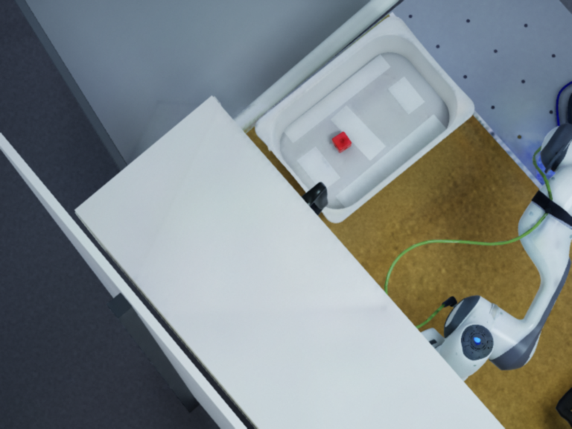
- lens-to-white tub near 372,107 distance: 5.00 meters
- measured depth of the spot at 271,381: 4.28 meters
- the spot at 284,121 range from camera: 4.96 meters
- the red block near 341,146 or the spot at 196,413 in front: The red block near 341,146
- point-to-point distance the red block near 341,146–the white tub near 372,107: 0.12 meters
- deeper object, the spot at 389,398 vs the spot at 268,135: The spot at 268,135
